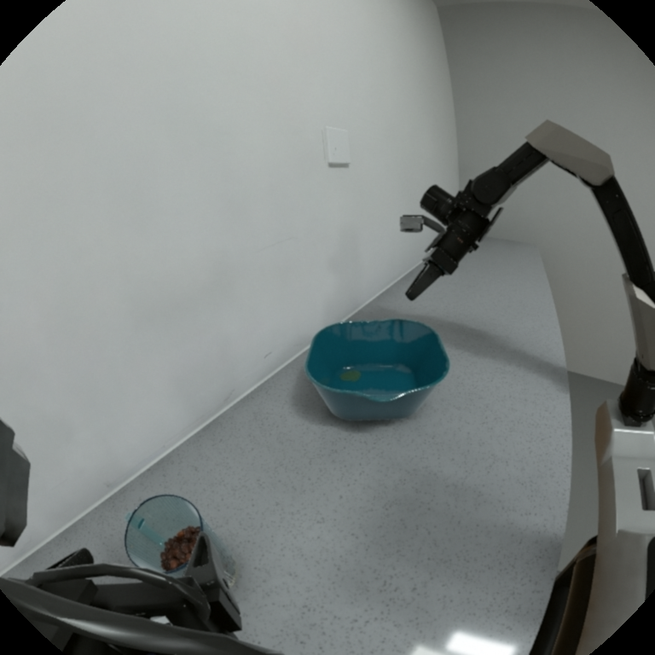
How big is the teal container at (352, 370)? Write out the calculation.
True size ≈ 21.7 cm
Edges: (305, 371), (449, 367)
Apparent size = √((449 − 305)² + (371 − 367)²) = 144 px
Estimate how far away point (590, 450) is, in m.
1.01
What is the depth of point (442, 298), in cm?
82.6
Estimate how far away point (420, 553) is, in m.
0.24
